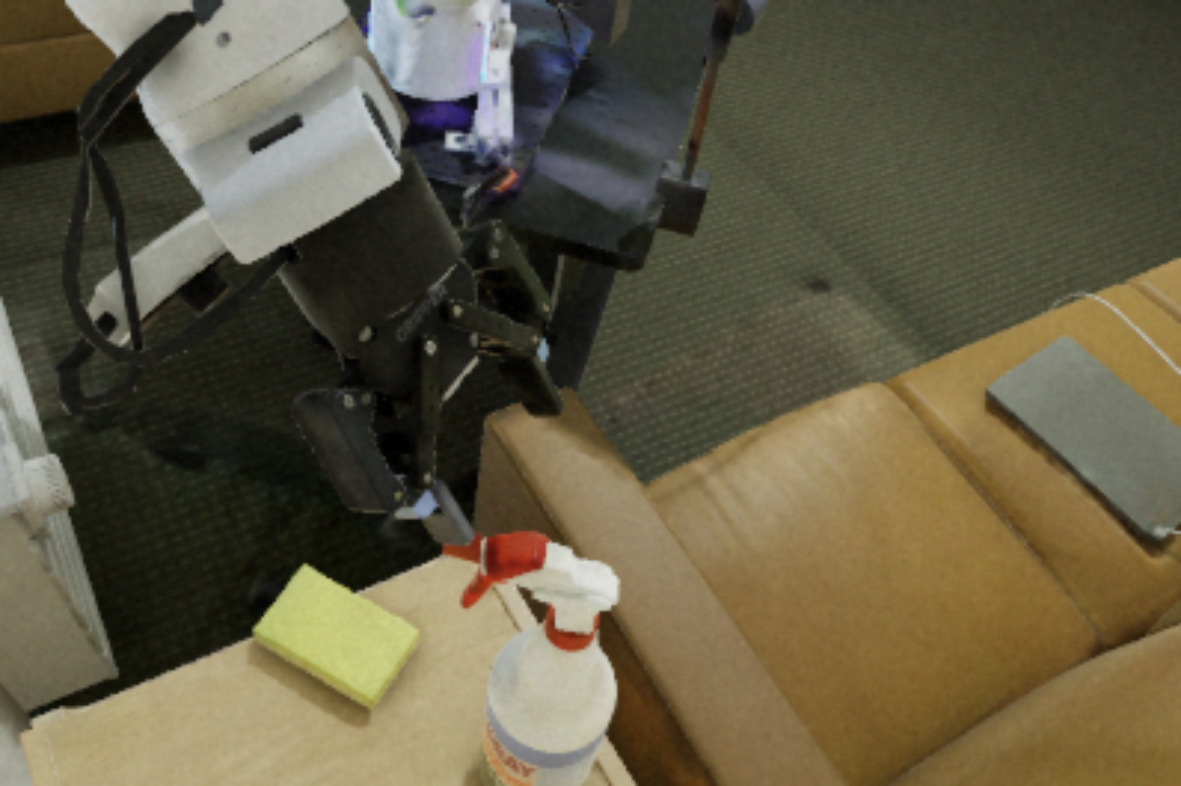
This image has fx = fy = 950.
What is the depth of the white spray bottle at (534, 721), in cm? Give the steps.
Actual span ≈ 7.7 cm
Edge pixels: (487, 708), (602, 740)
Span in pixels = √((602 - 487)² + (740 - 708)²) = 119 px
Depth = focal length · actual span / span in pixels = 950 · 7.7 / 119 = 61.5 cm
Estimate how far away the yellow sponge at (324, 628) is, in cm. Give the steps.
Actual span ≈ 11.8 cm
Edge pixels: (276, 599), (397, 671)
Span in pixels = √((397 - 276)² + (671 - 599)²) = 141 px
Depth = focal length · actual span / span in pixels = 950 · 11.8 / 141 = 79.5 cm
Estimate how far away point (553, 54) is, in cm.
133.0
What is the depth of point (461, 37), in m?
1.116
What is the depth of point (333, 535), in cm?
165.8
